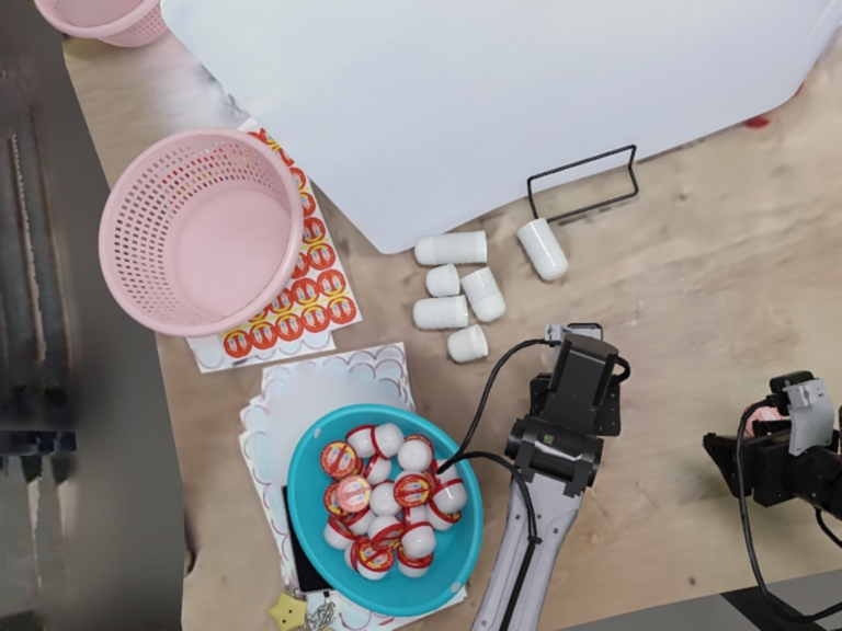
the pink plastic basket @ x=254, y=247 measured width	304 mm
the pink plastic basket @ x=254, y=247 distance to camera	1098 mm
